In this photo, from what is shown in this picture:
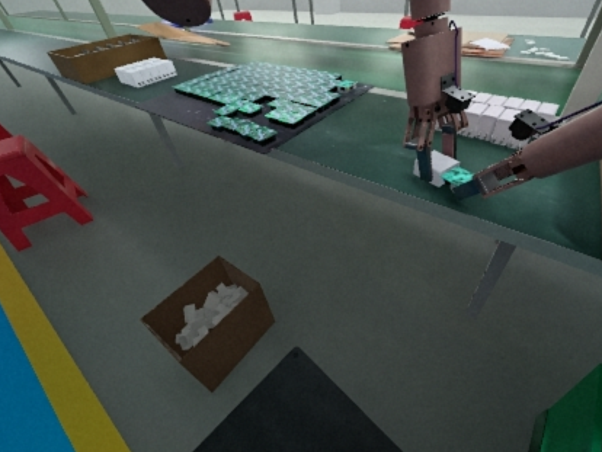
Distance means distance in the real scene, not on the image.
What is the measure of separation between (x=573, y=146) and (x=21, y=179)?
2.08 meters

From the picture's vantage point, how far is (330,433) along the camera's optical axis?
60.8cm

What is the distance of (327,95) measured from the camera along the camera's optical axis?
71.2cm

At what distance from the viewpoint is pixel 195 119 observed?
743mm

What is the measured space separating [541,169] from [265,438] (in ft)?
2.26

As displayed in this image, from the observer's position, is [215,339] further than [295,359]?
Yes

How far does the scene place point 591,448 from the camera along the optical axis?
1.582ft

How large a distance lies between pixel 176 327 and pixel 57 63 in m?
1.11

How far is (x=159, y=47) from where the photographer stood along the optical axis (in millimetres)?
1224

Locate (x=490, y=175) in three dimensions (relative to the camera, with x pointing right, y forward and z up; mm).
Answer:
(239, 327, 65)

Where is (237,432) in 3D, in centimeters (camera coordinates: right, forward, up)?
(-12.3, 64.5, -43.1)

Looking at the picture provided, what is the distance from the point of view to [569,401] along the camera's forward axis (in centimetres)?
63.5

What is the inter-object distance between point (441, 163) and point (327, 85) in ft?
1.55

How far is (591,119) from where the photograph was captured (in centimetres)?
21.1

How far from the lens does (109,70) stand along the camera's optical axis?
1144mm

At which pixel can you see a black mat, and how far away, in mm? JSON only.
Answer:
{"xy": [191, 116], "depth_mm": 761}

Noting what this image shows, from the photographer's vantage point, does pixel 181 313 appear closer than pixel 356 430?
No

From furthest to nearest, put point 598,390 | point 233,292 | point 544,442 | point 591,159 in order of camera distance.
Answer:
point 233,292, point 544,442, point 598,390, point 591,159

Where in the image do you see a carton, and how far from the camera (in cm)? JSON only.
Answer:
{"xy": [141, 48], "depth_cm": 118.5}
